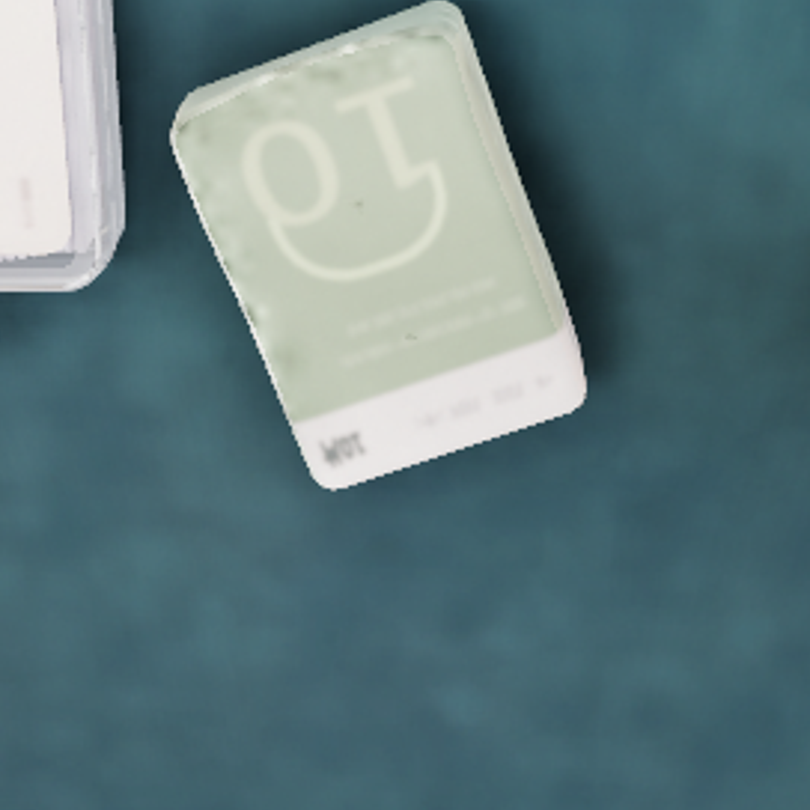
(1) i wonder if the green small box at pixel (415,296) is wider than 4 inches
Solution: No
(2) Measure longest side of the green small box at pixel (415,296). Report lengths in inches.
Solution: 2.9
